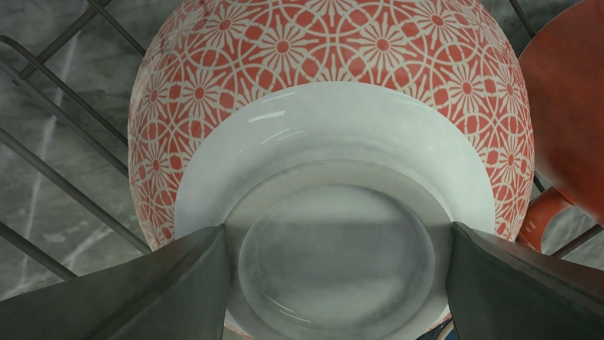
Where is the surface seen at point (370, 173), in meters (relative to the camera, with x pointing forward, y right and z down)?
(0.098, 0.013, 0.001)

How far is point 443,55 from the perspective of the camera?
11.2 cm

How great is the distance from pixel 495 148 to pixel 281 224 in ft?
0.16

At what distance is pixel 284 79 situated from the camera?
0.349 ft

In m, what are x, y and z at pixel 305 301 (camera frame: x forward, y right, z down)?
(0.119, 0.001, 0.029)

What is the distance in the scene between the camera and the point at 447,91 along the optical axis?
0.11 m

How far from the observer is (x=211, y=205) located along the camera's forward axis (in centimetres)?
11.2

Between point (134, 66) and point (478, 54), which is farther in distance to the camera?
point (134, 66)

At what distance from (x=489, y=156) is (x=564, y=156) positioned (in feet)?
0.30

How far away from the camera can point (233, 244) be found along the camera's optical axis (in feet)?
0.35

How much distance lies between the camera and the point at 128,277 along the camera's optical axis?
0.07 meters

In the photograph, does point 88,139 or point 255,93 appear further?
point 88,139

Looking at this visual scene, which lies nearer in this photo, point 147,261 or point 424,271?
point 147,261

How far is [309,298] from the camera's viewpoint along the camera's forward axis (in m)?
0.12

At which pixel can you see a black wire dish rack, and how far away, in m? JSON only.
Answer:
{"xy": [36, 65], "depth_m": 0.191}

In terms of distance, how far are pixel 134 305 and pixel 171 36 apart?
3.49 inches

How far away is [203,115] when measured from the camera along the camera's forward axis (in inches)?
4.39

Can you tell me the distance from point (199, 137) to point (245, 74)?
1.6 centimetres
